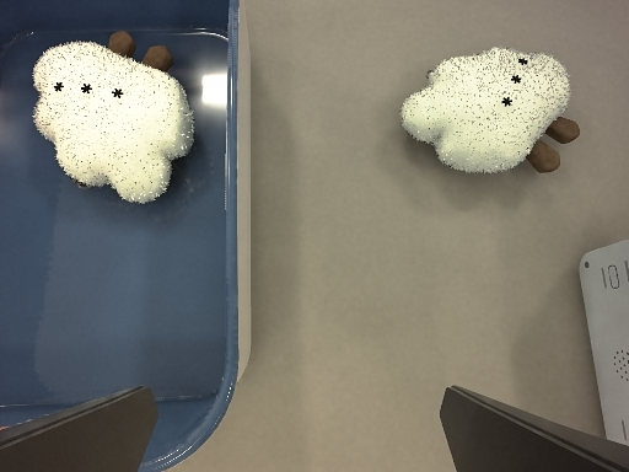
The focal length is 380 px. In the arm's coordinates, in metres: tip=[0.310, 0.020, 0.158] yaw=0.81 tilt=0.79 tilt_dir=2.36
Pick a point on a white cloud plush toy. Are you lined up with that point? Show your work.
White cloud plush toy: pixel (509, 108)
Going straight down, the gripper lands at: (302, 362)
Error right in the picture ≈ 0.120 m
Error up in the picture ≈ 0.145 m
Picture right, in the arm's axes = (cos(yaw), sin(yaw)) = (cos(0.81), sin(0.81)) = (0.689, 0.724)
Picture up, in the arm's axes = (-sin(yaw), cos(yaw)) = (-0.724, 0.689)
Move = error right * picture right + error up * picture up = 0.120 * (0.689, 0.724) + 0.145 * (-0.724, 0.689) = (-0.022, 0.187) m
Target = tip + move = (0.310, 0.020) + (-0.022, 0.187) = (0.288, 0.207) m
Length of the move = sqrt((-0.022)^2 + 0.187^2) = 0.188 m
Lined up (within 0.02 m)? 0.188 >= 0.02, so no
